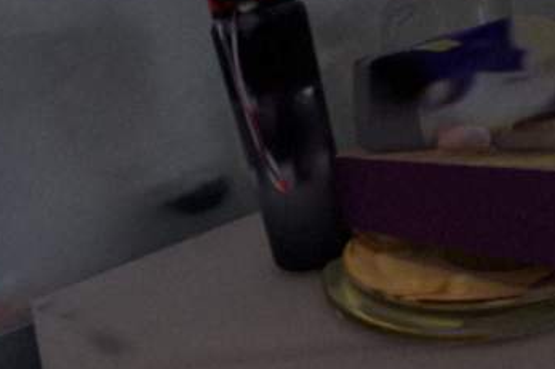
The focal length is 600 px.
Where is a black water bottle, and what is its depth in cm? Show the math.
Pixel: (301, 130)
Endpoints: (233, 117), (325, 97)
Size in the image = √((325 - 233)² + (117 - 97)²) = 94 px
Actual size ≈ 8.0 cm
Depth = focal length × actual size / size in the image = 600 × 8.0 / 94 = 51.1 cm
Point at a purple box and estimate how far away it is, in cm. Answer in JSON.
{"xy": [429, 208], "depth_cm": 44.9}
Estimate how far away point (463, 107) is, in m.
0.451
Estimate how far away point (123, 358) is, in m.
0.491
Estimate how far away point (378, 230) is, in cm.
50.3
